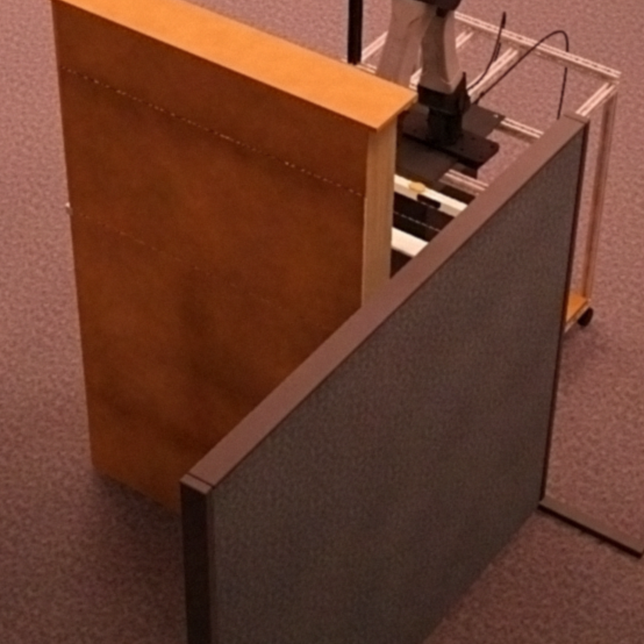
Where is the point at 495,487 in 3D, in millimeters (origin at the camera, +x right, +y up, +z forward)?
(310, -296, 3563)

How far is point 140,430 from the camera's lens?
12.208 ft

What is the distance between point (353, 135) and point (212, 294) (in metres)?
0.52

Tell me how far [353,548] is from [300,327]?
0.39 m

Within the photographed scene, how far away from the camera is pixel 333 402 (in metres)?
2.83

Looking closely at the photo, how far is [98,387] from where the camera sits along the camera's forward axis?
12.219 feet

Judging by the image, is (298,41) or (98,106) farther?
(298,41)

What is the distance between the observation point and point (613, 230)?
4464 millimetres

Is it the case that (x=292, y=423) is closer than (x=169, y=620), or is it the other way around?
(x=292, y=423)

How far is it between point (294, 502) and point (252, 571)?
0.12 metres

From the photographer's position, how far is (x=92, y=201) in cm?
341.7

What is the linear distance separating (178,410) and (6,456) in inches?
18.79

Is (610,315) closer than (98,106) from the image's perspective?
No

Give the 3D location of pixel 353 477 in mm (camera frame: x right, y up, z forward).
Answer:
(48, -233, 2996)

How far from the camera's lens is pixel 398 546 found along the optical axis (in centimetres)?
326.8

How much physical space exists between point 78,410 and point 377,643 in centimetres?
94.1

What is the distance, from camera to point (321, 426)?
2.82 m

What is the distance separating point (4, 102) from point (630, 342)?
1.66 metres

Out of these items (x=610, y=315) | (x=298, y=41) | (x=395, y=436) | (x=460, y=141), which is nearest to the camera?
(x=395, y=436)

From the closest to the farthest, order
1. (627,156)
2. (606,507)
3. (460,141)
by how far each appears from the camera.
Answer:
(460,141), (606,507), (627,156)

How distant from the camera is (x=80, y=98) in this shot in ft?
10.76

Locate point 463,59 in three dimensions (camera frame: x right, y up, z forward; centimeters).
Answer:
(35.3, 65.6, 497.3)

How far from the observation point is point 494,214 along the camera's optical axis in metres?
3.05
